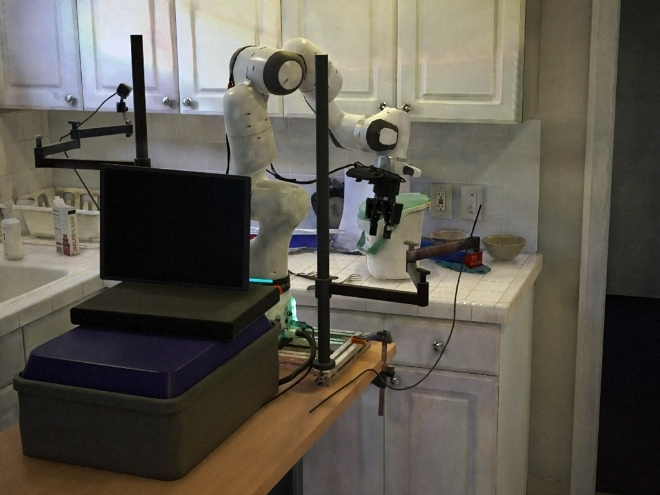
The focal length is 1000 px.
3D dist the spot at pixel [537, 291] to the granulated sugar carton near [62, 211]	1.64 m
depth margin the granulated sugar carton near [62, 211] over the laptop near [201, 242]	1.19 m
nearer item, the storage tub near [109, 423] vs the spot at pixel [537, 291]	The storage tub near [109, 423]
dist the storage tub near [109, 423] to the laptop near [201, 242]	0.51 m
